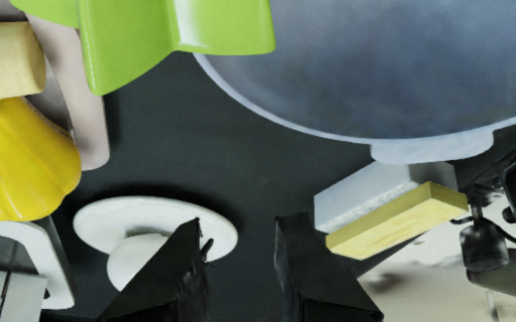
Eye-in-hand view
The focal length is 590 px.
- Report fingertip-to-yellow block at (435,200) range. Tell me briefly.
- 16.5 centimeters in a straight line.
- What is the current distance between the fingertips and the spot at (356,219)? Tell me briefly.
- Around 19.3 centimeters to the spot at (356,219).
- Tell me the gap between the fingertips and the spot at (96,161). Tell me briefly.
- Distance is 17.3 centimeters.
